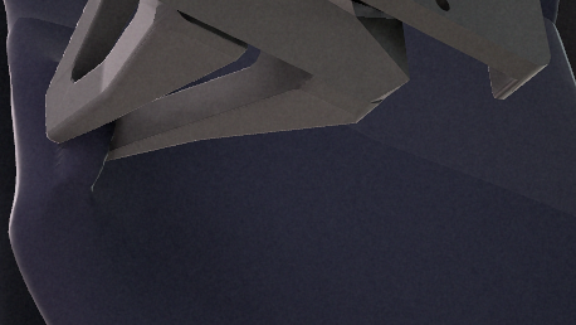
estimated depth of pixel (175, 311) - 54 cm
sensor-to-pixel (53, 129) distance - 52 cm
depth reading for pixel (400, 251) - 59 cm
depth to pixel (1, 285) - 59 cm
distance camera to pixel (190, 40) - 47 cm
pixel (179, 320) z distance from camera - 54 cm
